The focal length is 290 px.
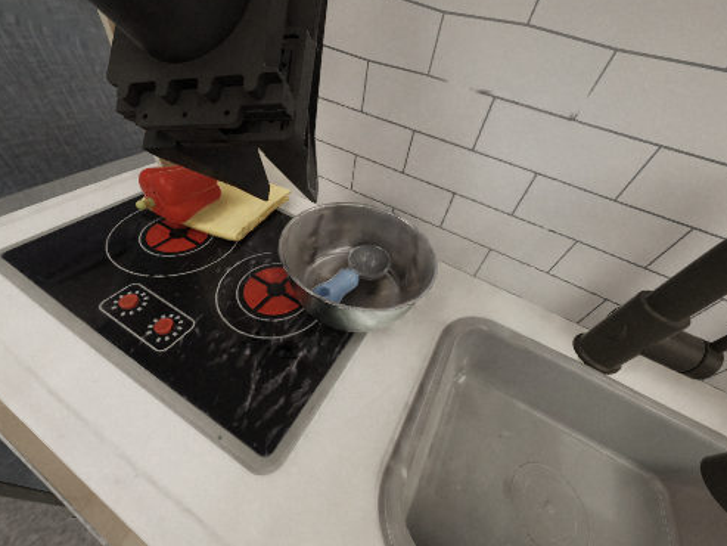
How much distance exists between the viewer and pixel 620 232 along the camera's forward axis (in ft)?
0.692

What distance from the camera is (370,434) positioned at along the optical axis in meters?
0.178

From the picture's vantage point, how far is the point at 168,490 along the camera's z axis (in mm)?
145

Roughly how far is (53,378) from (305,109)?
0.706ft

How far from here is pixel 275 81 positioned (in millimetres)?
109

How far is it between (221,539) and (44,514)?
0.801 metres

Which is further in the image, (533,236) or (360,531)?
(533,236)

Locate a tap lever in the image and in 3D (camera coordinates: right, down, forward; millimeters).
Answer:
(704,371), at (231, 67, 200)

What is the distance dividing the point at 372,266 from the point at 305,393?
4.89 inches

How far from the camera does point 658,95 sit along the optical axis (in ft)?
0.538

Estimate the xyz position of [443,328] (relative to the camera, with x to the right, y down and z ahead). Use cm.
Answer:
(6.5, 4.6, 24.0)

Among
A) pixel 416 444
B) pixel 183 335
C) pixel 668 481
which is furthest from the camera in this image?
pixel 668 481

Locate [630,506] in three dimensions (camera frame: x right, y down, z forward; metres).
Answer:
(0.210, 0.184, 0.230)

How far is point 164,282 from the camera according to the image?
225 mm

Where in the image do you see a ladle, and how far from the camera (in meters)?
[366,257], 0.266 meters

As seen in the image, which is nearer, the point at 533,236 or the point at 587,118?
the point at 587,118

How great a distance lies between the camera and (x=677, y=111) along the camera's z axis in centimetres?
16.4

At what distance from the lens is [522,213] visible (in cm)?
23.5

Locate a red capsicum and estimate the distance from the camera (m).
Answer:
(171, 185), 0.235 m

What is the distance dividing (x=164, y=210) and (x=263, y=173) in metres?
0.110
